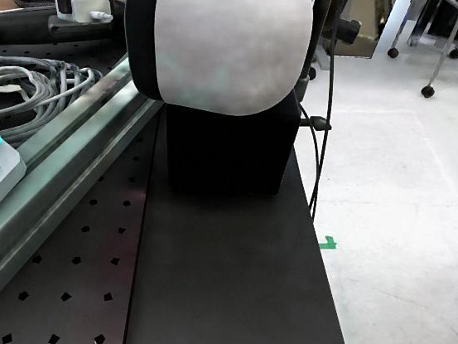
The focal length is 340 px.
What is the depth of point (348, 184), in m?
1.380
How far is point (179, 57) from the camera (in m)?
0.176
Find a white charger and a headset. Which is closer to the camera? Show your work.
White charger: pixel (96, 12), depth ≈ 32.4 cm
Headset: pixel (240, 12), depth ≈ 15.7 cm
Compare the depths: 15.7 < 32.4
Answer: headset
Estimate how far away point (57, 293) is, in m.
0.207
